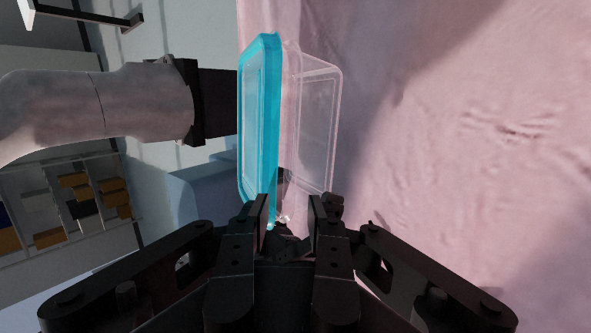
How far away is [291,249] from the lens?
0.206 metres

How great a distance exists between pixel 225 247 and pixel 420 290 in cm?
7.0

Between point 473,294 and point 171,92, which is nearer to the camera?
point 473,294

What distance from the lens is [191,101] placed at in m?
0.446

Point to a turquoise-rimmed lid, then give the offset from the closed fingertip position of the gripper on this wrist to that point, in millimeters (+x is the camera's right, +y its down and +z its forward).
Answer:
(257, 164), offset (-24, -31, 24)

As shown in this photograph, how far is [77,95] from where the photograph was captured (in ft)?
1.107

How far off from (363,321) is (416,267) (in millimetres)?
33

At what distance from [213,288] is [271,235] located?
191mm

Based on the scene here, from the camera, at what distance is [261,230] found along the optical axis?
0.127 meters

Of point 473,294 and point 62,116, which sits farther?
point 62,116

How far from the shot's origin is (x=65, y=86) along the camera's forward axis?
1.084ft

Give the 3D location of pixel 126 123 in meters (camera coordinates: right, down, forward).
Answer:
(-0.287, -0.073, 0.393)

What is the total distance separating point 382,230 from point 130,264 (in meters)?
0.102

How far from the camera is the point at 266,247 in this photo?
0.808ft

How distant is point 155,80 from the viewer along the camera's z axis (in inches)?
16.34

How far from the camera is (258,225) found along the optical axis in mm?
122

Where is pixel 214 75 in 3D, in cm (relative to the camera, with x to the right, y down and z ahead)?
(-16.4, -18.3, 46.7)
